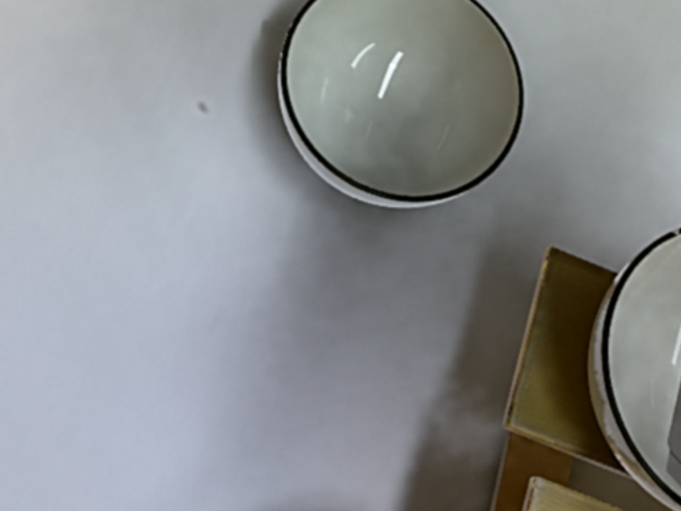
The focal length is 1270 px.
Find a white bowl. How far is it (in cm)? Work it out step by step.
Pixel: (377, 104)
Endpoints: (279, 87), (524, 87)
Span in the image = 524 − 279 = 245 px
True span ≈ 11.5 cm
Distance from the camera = focal length × true span ÷ span in the image = 1270 × 11.5 ÷ 245 = 59.6 cm
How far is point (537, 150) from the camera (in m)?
0.64
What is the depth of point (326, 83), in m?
0.61
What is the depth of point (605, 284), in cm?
54.0
